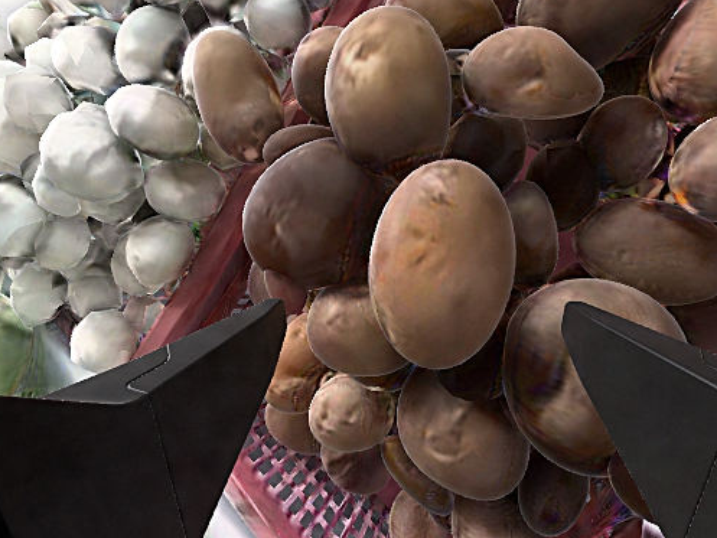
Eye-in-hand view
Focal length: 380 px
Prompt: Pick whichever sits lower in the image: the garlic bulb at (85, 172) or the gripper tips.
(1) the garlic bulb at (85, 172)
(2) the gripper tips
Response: 2

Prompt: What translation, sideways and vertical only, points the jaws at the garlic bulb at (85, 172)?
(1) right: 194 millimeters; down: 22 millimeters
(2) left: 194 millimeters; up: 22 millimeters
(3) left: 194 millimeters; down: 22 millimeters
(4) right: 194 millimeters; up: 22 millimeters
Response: 2

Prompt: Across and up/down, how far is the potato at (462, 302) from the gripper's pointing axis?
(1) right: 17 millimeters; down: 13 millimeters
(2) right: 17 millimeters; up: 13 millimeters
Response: 1

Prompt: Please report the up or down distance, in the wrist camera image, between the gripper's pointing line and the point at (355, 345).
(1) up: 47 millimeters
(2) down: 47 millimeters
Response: 2

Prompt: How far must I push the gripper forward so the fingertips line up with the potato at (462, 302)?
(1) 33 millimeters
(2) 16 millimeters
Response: 1

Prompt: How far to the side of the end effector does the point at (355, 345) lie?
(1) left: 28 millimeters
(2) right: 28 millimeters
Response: 1

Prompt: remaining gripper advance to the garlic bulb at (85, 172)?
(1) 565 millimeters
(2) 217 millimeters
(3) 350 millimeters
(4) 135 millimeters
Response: 4

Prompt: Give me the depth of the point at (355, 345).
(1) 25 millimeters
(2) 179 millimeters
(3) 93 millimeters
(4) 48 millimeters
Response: 2

